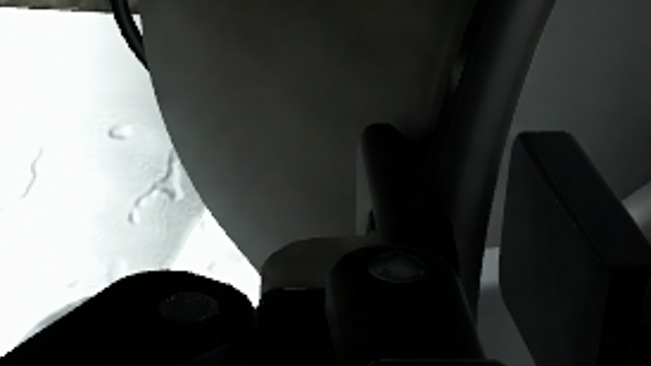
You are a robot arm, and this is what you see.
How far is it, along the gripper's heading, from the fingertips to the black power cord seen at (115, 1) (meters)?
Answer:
0.367 m
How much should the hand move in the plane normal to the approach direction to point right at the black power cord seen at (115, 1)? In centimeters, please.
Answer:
7.1 cm left, then 8.4 cm down
